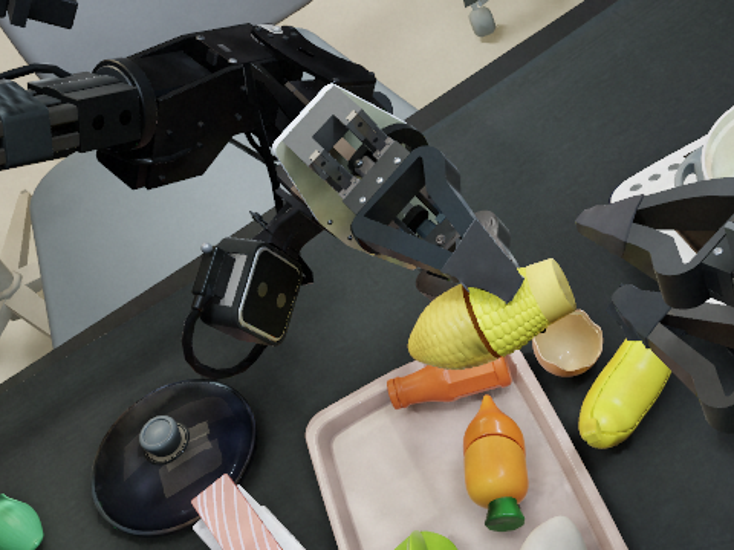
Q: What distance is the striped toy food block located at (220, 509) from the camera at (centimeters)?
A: roughly 64 cm
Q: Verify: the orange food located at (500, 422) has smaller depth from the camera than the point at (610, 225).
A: no
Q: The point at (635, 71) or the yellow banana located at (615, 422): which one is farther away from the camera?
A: the point at (635, 71)
